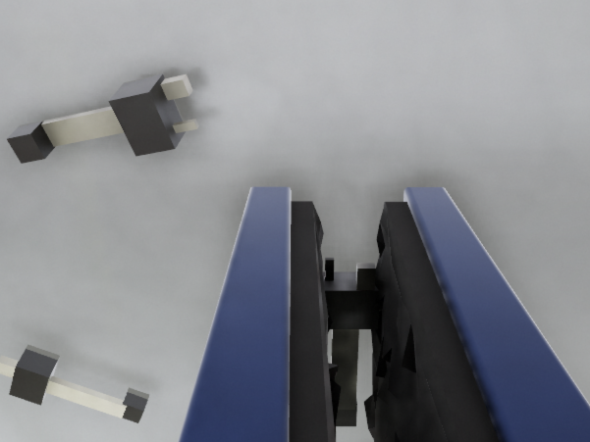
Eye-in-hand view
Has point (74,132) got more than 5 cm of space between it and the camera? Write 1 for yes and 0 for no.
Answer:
1
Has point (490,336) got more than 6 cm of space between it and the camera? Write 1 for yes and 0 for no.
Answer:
0
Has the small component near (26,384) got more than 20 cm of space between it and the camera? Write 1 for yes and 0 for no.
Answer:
0
